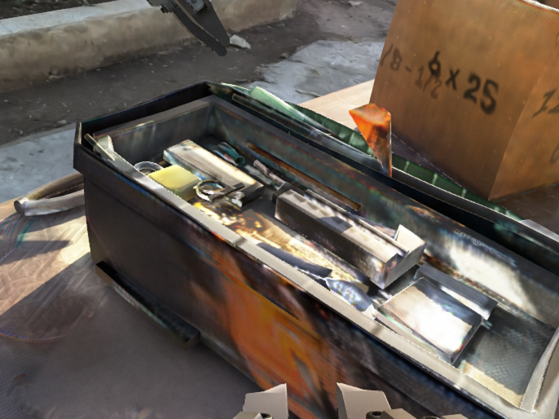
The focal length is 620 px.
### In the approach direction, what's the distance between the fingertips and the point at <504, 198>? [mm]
374 mm

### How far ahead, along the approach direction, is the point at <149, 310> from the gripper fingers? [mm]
176 mm

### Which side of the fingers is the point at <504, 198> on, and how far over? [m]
0.203 m right

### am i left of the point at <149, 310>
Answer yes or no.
No

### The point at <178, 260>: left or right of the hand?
Left

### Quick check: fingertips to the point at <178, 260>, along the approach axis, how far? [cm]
14.5 cm

